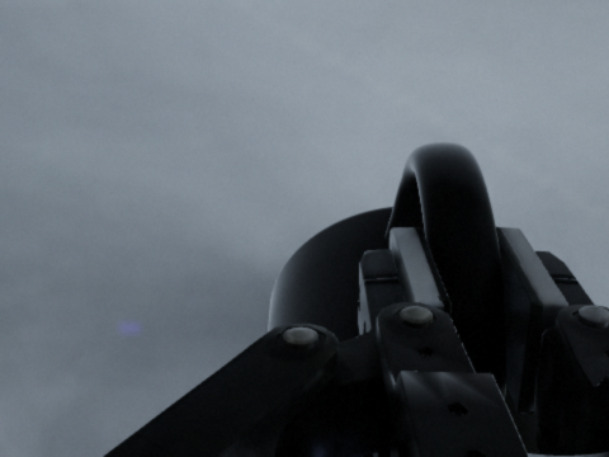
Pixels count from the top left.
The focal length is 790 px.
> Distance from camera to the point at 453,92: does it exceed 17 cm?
yes
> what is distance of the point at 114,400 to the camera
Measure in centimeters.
29.2 cm
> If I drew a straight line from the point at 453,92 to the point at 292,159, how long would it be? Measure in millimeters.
64 mm
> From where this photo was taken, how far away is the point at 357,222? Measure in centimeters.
22.6 cm
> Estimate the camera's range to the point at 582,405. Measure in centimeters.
11.3 cm
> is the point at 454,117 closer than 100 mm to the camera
no
